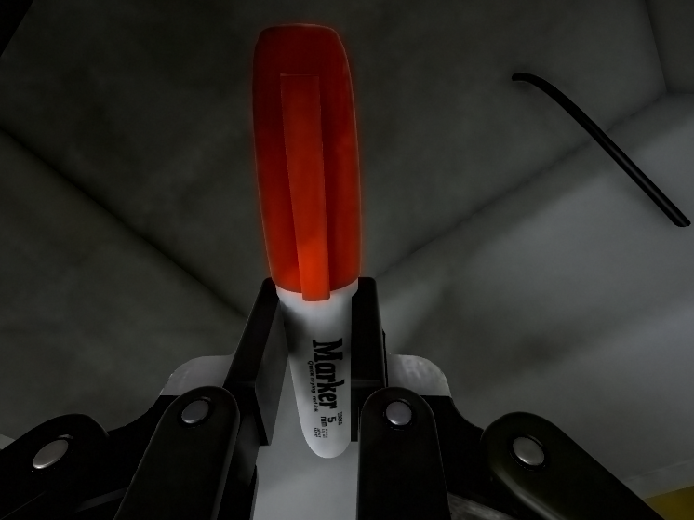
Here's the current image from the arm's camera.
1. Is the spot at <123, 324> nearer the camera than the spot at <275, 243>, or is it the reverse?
The spot at <275, 243>
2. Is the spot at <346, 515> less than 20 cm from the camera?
Yes
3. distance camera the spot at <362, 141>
17.4 cm
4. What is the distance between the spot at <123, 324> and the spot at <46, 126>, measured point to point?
11.4 cm
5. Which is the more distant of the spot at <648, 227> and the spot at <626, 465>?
The spot at <648, 227>
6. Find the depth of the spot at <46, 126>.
17.0 cm
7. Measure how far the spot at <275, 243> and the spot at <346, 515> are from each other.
11.1 cm
